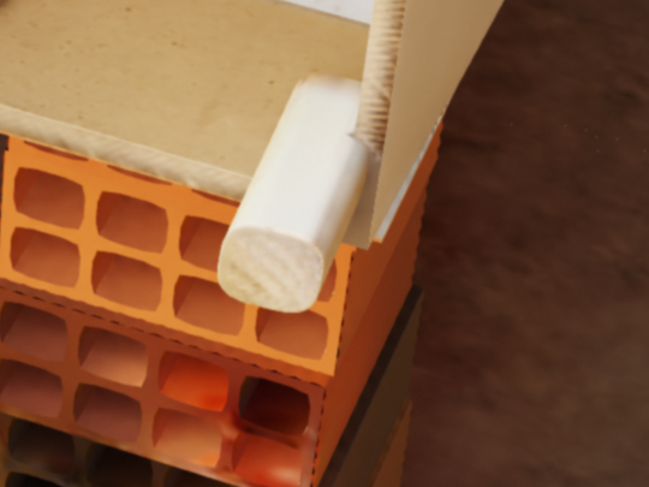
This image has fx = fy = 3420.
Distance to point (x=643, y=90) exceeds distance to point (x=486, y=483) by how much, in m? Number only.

0.39

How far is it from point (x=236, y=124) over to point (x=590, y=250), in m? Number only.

1.16

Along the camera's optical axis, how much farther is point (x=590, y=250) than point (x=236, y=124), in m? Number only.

1.13

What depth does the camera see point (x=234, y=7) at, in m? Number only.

1.77

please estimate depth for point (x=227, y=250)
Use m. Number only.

1.60

